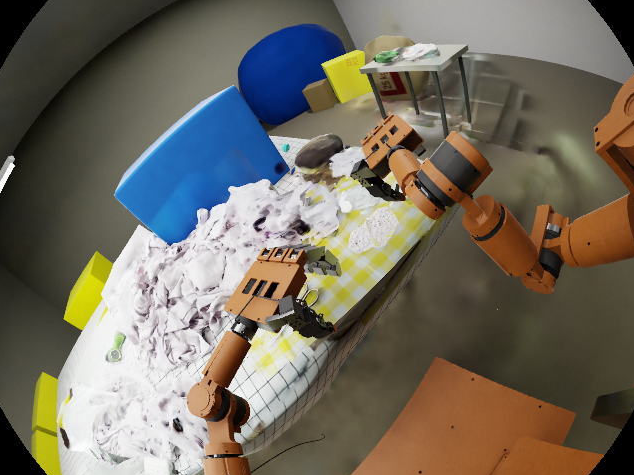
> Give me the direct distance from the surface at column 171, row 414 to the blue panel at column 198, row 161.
32.0 inches
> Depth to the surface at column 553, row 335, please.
28.5 inches
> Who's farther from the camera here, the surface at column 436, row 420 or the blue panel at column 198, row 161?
The blue panel at column 198, row 161
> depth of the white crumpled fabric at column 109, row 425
20.4 inches
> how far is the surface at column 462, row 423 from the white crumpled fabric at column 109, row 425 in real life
50.9 inches
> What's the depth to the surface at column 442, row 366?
27.5 inches
